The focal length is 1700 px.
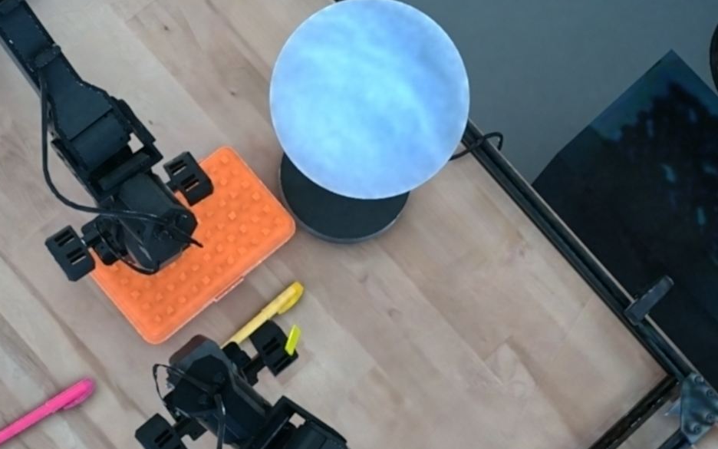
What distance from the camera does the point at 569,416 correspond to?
1938 millimetres

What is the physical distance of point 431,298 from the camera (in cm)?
195.2

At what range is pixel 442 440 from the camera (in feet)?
6.286

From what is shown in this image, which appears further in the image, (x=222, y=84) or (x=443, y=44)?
(x=222, y=84)

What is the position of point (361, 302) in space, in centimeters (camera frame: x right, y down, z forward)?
(0.3, 8.9, 194.2)

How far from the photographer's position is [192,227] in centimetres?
167.4

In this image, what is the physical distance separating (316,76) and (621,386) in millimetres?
590

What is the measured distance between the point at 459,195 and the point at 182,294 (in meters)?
0.351

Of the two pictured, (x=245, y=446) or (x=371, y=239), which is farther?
(x=371, y=239)

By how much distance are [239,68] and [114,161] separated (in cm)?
35.6

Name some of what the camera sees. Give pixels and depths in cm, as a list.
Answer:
- lamp (382, 102): 158.5 cm
- yellow highlighter (275, 306): 191.8 cm
- pink highlighter (81, 392): 187.5 cm

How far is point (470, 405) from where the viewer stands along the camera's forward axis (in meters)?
1.928

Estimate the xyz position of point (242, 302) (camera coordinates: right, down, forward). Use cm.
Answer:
(-13.2, 8.9, 192.8)

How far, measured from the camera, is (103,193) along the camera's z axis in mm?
1637

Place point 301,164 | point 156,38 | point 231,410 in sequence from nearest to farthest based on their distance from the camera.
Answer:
point 231,410
point 301,164
point 156,38

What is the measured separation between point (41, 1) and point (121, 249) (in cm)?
37.3

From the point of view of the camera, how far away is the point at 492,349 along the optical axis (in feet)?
6.384

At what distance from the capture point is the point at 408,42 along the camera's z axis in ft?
5.259
